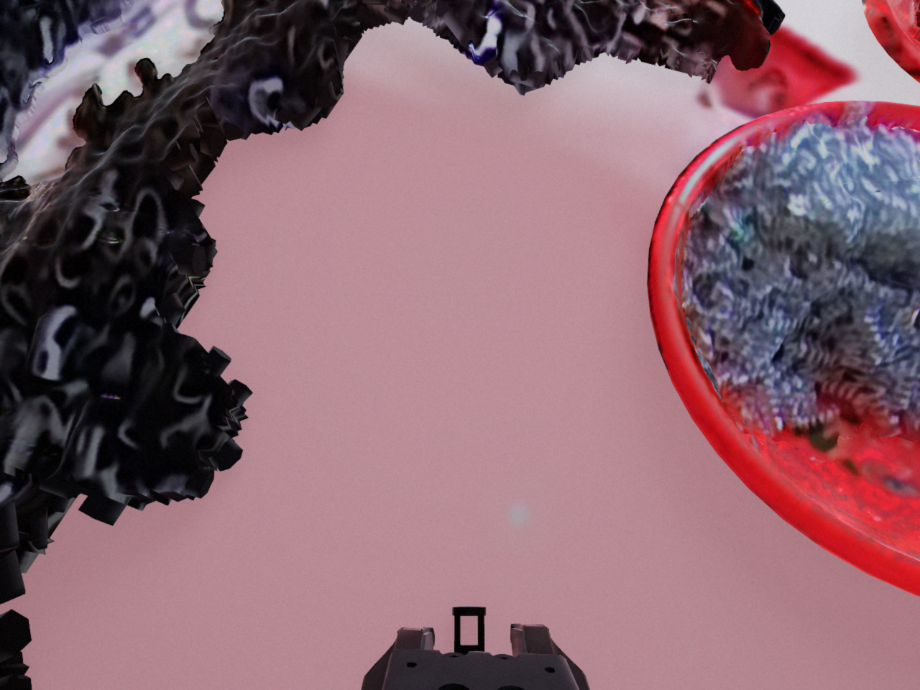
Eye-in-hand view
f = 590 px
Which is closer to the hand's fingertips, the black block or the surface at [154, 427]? the black block
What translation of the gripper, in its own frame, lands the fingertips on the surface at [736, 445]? right 9.5 cm, up 5.9 cm and forward 1.7 cm
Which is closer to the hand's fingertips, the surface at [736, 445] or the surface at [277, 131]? the surface at [736, 445]
